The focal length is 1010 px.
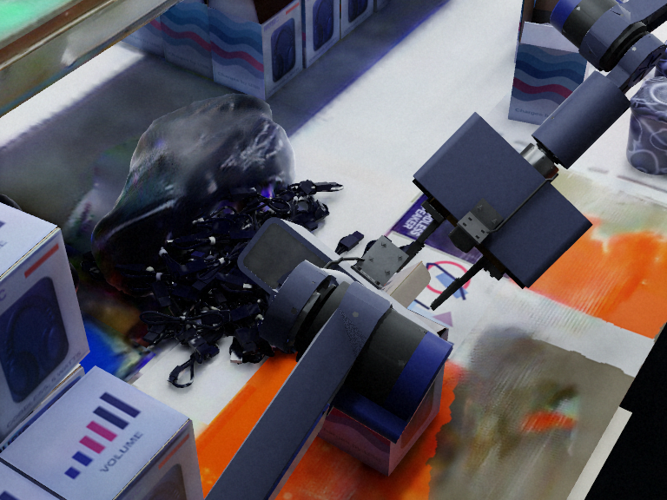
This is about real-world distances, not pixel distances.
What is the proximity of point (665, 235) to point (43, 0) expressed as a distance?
2.519ft

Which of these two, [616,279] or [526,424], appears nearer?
[526,424]

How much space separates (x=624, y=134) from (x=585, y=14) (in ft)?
1.562

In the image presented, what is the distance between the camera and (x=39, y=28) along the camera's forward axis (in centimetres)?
78.4

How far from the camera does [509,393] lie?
1.032 meters

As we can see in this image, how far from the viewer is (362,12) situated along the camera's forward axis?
1573mm

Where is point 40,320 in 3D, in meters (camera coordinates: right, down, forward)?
(-0.197, 0.048, 0.681)

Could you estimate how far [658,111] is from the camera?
123.0 centimetres

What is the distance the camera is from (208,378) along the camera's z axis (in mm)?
1047

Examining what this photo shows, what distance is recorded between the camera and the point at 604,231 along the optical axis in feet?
3.994

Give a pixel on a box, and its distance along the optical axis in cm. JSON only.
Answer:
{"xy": [321, 11], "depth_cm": 146.3}

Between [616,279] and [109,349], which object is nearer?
[109,349]

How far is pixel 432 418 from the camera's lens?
1.002 meters

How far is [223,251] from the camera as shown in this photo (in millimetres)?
1117

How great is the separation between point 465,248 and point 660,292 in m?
0.344

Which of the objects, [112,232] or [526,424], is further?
[112,232]

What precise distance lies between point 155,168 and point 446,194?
351 millimetres

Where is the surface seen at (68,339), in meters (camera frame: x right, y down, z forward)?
(-0.188, 0.064, 0.718)
